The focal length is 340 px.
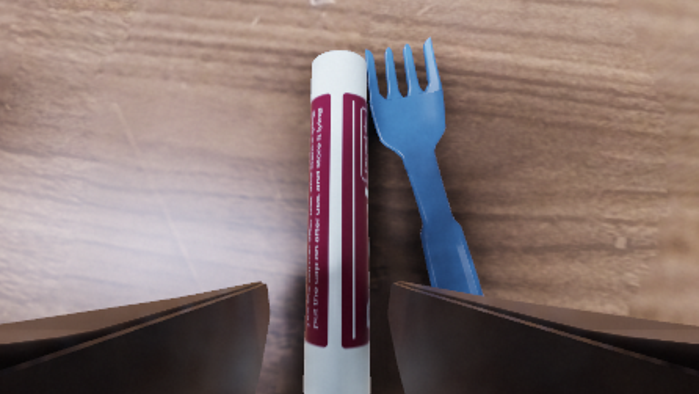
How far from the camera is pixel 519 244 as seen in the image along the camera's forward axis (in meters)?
0.110

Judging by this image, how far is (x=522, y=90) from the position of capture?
116 millimetres

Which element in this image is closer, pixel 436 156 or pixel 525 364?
pixel 525 364

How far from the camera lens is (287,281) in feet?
0.332

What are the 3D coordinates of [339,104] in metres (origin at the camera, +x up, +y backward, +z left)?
(0.026, -0.091, 0.003)

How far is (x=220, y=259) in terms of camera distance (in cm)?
10.0

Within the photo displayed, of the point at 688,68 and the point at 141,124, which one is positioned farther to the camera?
the point at 688,68

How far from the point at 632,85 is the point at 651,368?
135mm

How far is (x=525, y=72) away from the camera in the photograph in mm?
117

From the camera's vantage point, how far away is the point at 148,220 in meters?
0.098

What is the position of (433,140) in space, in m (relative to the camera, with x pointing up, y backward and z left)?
(0.018, -0.108, -0.026)

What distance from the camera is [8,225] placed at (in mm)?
94

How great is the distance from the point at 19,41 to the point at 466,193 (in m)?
0.154

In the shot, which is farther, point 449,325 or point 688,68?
point 688,68

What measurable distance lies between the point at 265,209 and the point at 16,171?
78mm

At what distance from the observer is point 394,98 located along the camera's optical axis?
0.346 ft

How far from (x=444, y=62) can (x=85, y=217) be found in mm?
125

